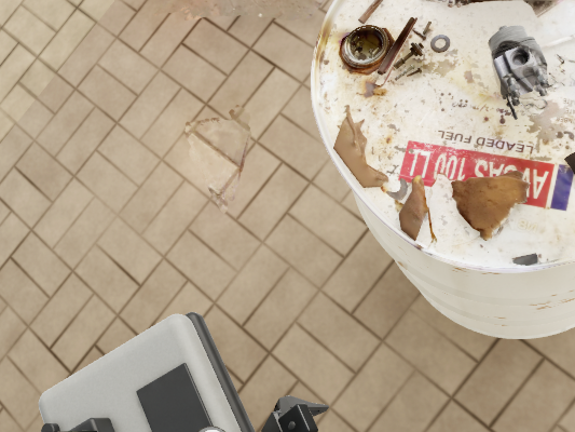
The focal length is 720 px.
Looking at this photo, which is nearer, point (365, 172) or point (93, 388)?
point (365, 172)

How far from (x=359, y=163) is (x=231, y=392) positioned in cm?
95.9

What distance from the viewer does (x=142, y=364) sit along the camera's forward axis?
1.812 meters

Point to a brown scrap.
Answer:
(351,149)

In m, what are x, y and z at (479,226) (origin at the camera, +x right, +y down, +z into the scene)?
(0.261, 0.014, 0.981)

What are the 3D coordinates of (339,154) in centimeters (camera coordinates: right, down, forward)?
(7.8, -9.1, 107.9)

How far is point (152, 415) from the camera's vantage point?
1.762 m

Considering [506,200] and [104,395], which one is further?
[104,395]

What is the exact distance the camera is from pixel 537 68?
947 mm

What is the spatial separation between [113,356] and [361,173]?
1052 millimetres

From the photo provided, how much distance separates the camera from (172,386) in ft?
5.794

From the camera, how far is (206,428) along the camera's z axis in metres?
0.976

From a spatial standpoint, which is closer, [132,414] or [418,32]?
[418,32]

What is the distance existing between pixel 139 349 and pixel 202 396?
213 millimetres

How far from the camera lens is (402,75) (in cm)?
107.8

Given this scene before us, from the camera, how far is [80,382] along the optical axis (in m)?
1.851

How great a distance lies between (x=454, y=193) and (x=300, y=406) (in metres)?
0.361

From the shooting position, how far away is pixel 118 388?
1816 millimetres
